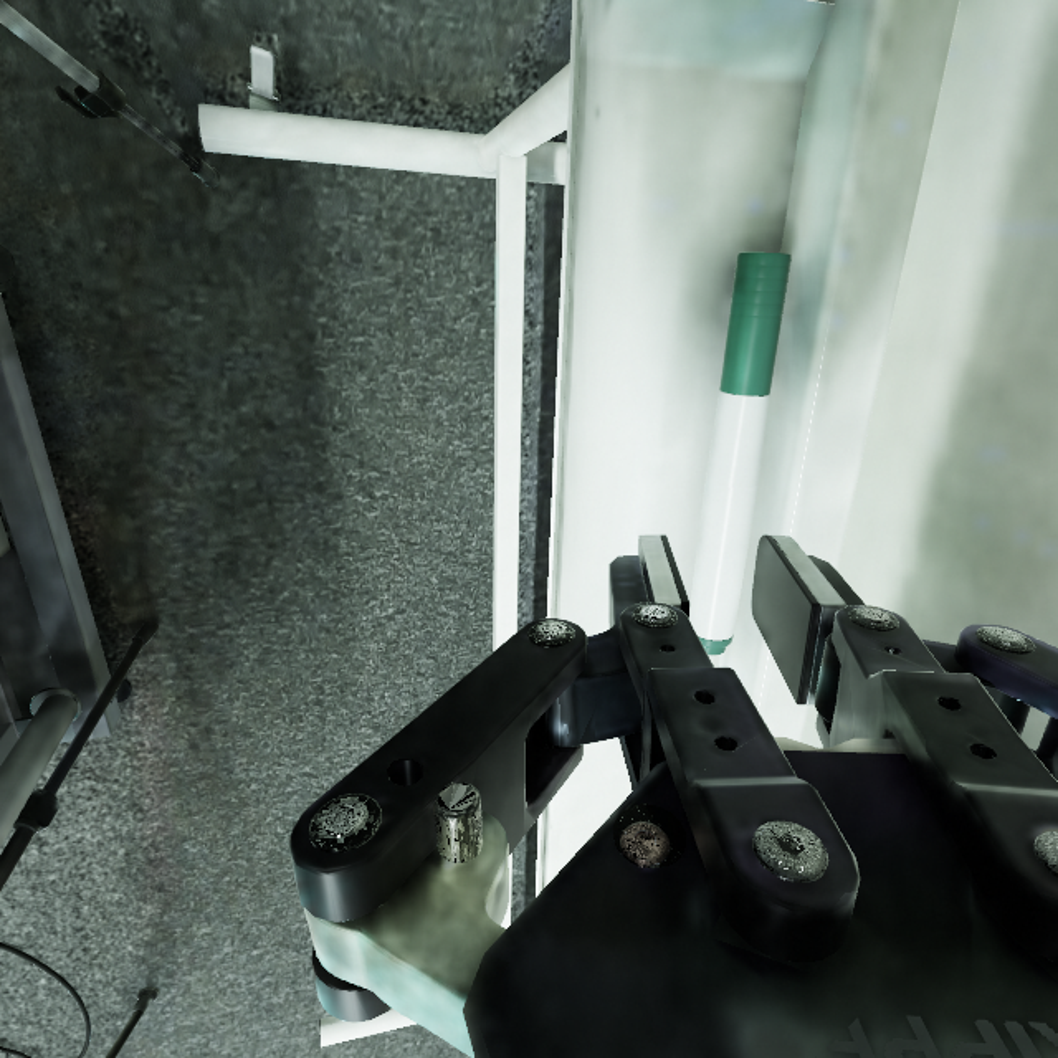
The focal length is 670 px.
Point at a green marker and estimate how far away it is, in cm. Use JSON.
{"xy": [743, 460], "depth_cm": 21.9}
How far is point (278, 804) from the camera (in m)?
1.024
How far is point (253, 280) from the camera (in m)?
0.762
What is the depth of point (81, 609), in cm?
81.3
